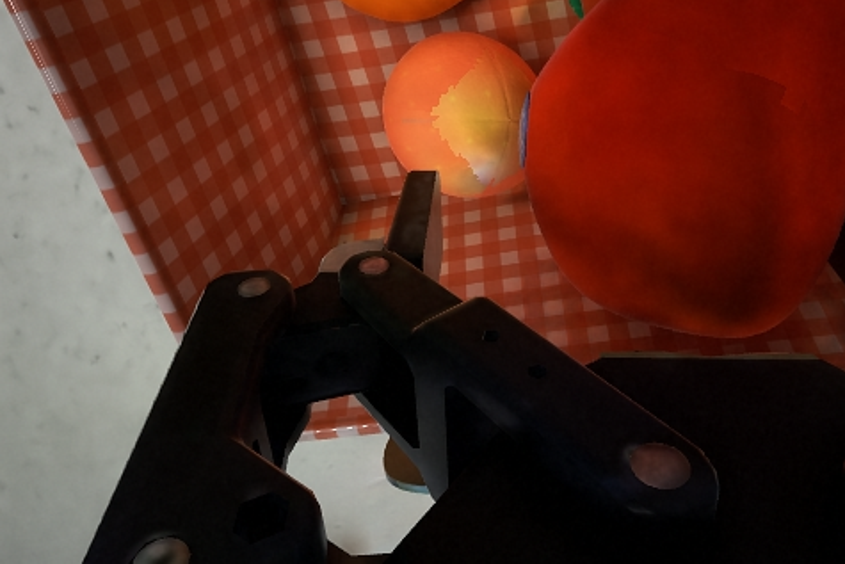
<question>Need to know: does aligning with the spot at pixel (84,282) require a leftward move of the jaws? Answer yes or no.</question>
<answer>Yes.</answer>
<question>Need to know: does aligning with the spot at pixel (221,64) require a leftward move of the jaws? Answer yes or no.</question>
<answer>Yes.</answer>
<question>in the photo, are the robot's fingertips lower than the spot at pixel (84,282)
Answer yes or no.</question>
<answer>No.</answer>
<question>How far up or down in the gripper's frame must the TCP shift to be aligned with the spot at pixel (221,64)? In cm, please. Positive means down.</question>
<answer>-1.9</answer>
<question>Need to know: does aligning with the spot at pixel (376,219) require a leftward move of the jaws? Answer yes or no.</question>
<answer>Yes.</answer>
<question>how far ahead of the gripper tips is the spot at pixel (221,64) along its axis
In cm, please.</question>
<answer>2.2</answer>
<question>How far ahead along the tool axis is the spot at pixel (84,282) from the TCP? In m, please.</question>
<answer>0.071</answer>
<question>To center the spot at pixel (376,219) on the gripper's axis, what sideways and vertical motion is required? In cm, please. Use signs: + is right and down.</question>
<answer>[-6.9, 4.1]</answer>
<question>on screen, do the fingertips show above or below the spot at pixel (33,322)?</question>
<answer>Above.</answer>
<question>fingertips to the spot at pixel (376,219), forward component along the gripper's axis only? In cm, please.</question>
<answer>5.0</answer>
